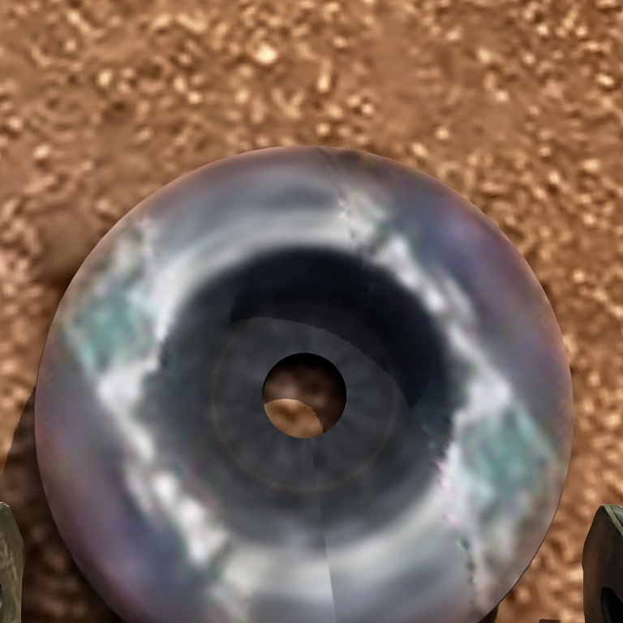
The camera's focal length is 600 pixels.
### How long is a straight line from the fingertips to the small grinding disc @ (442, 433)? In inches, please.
1.2 in.

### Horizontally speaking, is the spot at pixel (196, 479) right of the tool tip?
No.

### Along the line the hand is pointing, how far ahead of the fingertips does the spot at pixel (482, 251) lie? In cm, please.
3.4 cm.

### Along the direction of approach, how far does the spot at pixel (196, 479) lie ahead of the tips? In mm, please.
8 mm.

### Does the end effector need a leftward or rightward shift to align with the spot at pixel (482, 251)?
Right.

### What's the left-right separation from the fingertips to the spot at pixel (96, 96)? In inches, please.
1.7 in left.

